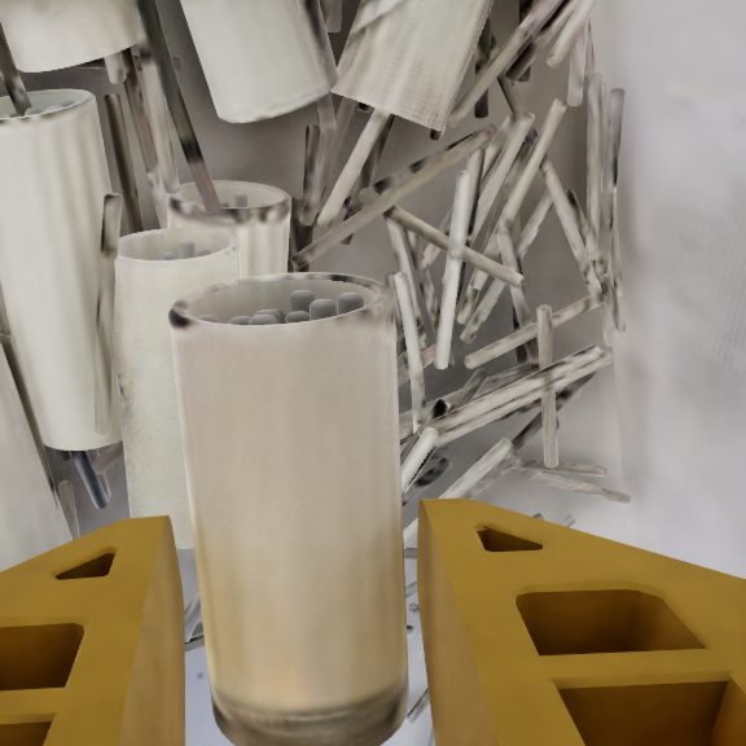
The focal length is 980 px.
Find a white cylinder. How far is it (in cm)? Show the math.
Pixel: (273, 501)
Edges: (190, 514), (402, 506)
Size in the image = √((402 - 190)² + (514 - 506)²) = 212 px
True size ≈ 2.0 cm
Distance = focal length · true size / size in the image = 980 · 2.0 / 212 = 9.2 cm
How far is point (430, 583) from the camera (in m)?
0.089
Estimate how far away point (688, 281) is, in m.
0.188
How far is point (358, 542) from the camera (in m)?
0.087
